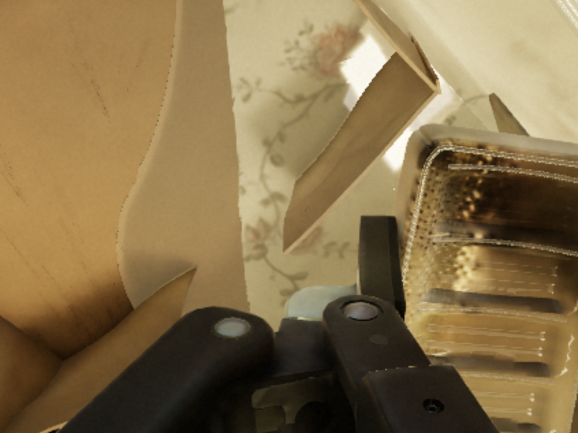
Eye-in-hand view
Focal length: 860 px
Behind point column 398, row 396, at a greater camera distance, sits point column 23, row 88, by 355mm.
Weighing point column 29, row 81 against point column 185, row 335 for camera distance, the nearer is point column 185, row 335.
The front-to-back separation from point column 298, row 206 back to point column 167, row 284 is 81mm.
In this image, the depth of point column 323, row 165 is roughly 440mm.
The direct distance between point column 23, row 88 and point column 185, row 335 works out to 366mm.
